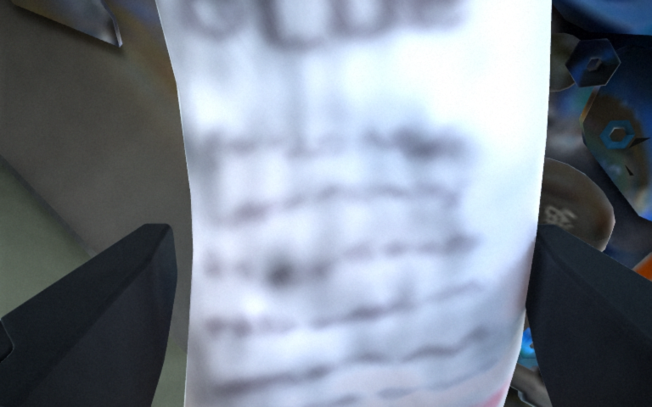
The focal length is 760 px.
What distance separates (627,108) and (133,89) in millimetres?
116

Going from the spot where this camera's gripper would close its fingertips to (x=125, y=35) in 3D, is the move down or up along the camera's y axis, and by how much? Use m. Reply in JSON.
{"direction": "up", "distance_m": 0.046}

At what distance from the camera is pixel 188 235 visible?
19.8cm

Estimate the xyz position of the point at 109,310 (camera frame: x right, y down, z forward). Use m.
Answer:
(-0.025, 0.013, 0.090)

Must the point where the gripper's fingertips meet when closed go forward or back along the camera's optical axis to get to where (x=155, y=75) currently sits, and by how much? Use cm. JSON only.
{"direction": "forward", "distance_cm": 5.7}

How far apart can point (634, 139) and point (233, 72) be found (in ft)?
0.407

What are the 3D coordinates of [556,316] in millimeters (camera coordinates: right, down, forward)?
(31, 15, 103)

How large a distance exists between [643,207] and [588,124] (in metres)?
0.028

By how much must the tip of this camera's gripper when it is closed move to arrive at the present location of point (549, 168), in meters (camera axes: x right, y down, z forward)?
(0.047, -0.016, 0.049)

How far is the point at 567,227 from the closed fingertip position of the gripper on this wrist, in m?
0.075

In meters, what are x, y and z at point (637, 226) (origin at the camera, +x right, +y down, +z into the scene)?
(0.080, 0.006, 0.197)

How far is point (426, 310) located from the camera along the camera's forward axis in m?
0.105

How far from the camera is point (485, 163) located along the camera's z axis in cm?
9.4

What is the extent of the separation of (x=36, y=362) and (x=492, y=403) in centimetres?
7.5

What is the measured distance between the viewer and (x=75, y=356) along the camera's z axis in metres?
0.081

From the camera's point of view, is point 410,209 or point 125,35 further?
point 125,35

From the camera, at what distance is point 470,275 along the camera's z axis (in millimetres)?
104

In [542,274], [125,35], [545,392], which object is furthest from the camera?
[545,392]

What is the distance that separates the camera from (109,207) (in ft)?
0.637

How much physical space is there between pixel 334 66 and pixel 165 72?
98 mm

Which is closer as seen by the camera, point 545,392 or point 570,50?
point 570,50

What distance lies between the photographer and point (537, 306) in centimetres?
11.1

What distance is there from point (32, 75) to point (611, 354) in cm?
14.3

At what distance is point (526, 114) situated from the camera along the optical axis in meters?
0.094

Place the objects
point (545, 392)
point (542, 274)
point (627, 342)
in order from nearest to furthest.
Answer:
point (627, 342), point (542, 274), point (545, 392)

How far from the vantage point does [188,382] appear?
0.111 m

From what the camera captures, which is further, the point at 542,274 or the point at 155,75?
the point at 155,75
